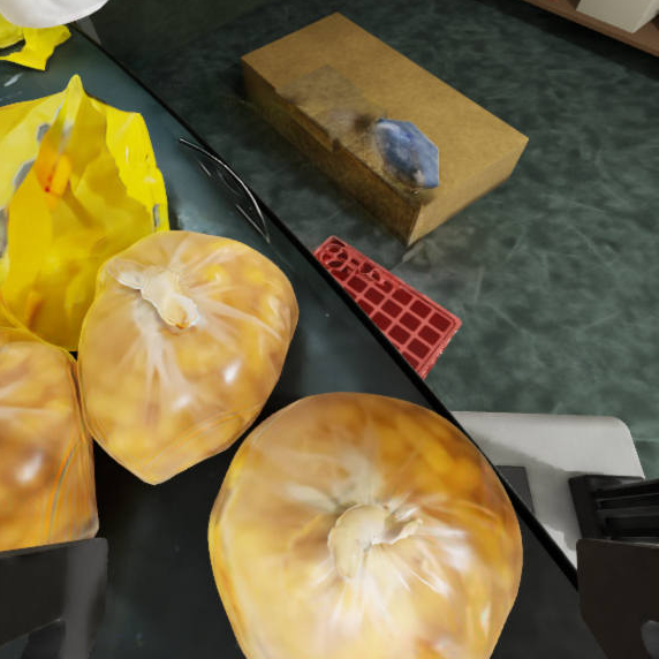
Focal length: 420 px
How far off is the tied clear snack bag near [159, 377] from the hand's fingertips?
162 millimetres.
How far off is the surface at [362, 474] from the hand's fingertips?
117 millimetres.
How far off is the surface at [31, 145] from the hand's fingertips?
319 millimetres.
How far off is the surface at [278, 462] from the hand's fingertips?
129 millimetres.
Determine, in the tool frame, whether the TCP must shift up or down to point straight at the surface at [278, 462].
Down.
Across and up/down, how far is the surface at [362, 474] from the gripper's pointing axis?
23 millimetres right; 19 millimetres down.
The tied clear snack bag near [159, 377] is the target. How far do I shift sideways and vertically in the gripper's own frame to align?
78 millimetres left; 21 millimetres up.
